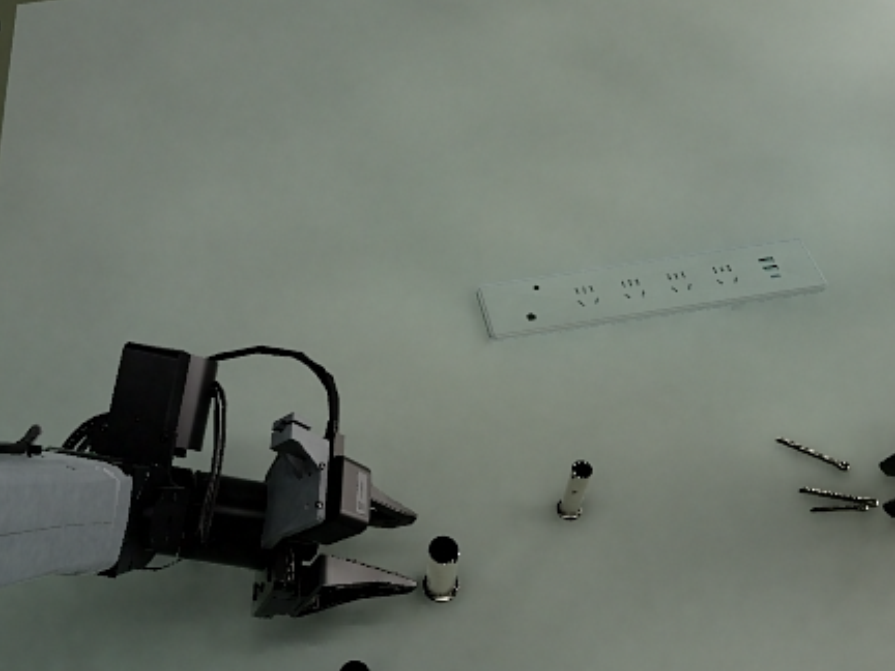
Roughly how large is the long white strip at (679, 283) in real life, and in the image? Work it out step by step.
Physical span ≈ 29.6 cm
Opposite edges: (482, 314), (816, 263)
Span in the image = √((816 − 482)² + (314 − 263)²) = 338 px
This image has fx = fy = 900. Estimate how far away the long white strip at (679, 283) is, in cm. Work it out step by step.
Depth = focal length × physical span / span in the image = 900 × 29.6 / 338 = 78.8 cm
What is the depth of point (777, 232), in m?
0.814
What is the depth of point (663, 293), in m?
0.777
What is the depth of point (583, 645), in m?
0.613
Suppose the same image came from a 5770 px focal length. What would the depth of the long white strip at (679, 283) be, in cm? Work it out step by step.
Depth = focal length × physical span / span in the image = 5770 × 29.6 / 338 = 505.3 cm
